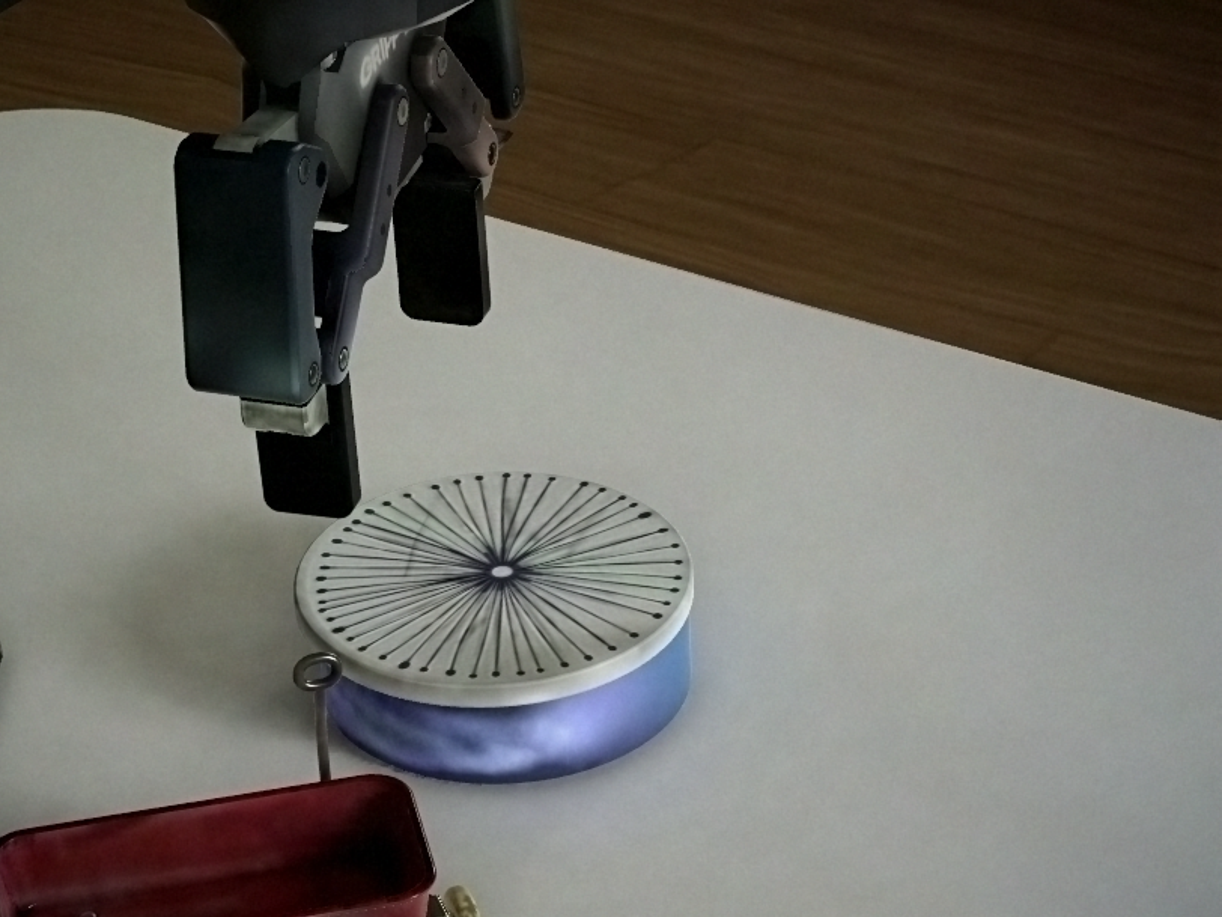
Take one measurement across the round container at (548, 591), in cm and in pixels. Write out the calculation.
Physical size: about 10.2 cm
Opposite edges: (293, 589), (693, 589)
Size in the image = 693 - 293 = 400 px
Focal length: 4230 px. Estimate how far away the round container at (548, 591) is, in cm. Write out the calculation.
Depth = focal length * physical size / size in the image = 4230 * 10.2 / 400 = 107.9 cm
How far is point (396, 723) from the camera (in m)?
1.060
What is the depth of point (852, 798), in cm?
104.7
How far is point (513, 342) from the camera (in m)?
1.253
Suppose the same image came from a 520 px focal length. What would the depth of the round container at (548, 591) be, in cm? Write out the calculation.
Depth = focal length * physical size / size in the image = 520 * 10.2 / 400 = 13.3 cm
